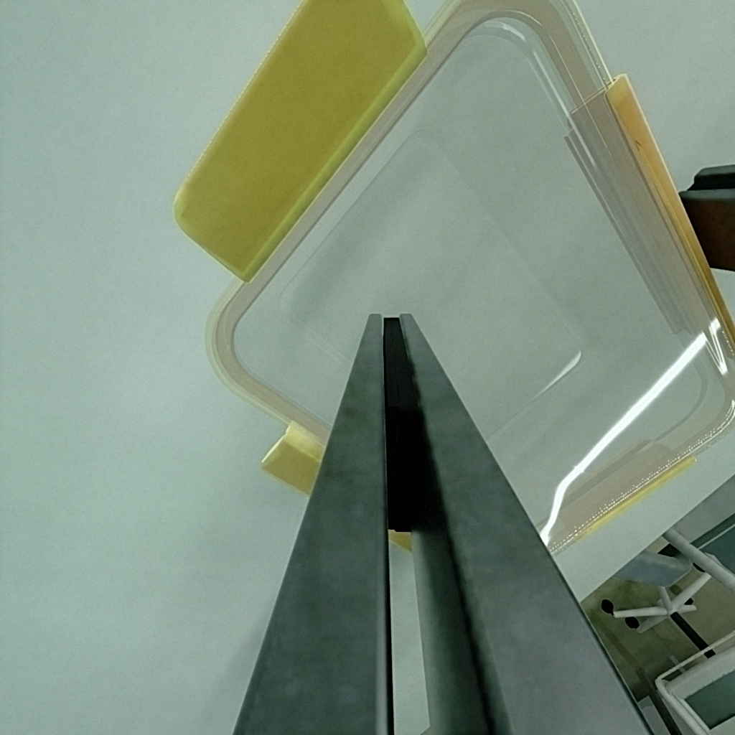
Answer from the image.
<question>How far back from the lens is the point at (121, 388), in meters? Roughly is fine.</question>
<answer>I'd estimate 0.17 m.</answer>
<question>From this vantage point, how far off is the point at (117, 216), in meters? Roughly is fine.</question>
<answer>Roughly 0.14 m.</answer>
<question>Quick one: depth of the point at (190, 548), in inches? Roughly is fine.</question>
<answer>About 9 in from the camera.</answer>
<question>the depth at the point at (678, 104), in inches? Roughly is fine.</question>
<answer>About 6 in.</answer>
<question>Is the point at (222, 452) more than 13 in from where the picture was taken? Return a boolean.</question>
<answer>False</answer>
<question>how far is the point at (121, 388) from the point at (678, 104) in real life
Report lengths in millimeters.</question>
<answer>Around 325 mm, point to point.</answer>
